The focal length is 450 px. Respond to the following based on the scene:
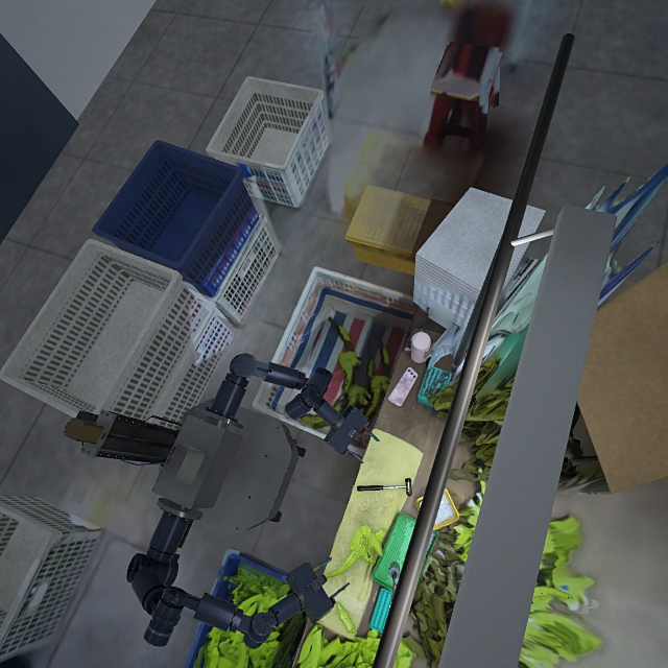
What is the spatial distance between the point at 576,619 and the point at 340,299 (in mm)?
1763

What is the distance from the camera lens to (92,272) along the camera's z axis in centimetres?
222.6

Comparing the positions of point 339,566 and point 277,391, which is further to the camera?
point 277,391

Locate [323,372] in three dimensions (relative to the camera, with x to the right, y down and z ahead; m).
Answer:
(-0.045, 0.155, 1.810)

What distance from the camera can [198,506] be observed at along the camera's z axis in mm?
1611

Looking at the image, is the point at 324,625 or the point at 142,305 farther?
the point at 142,305

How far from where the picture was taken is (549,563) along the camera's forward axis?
1509mm

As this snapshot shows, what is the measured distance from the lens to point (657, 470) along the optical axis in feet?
3.91

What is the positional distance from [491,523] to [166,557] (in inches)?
54.92

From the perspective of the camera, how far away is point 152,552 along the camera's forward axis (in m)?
1.57

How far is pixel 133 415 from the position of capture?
210.3 cm

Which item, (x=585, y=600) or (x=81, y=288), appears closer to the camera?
(x=585, y=600)

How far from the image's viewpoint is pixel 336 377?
256.0cm

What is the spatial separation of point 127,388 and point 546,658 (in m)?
1.88

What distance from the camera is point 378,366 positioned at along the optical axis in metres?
2.54

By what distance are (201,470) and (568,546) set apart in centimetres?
129.1

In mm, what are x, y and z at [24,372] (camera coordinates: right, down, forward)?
(-1437, 177, 2069)

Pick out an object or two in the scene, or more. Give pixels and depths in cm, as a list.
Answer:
- pale pink slab [399, 396]: 178.2 cm
- white crate [79, 357]: 233.5 cm
- yellow towel [366, 505]: 166.9 cm
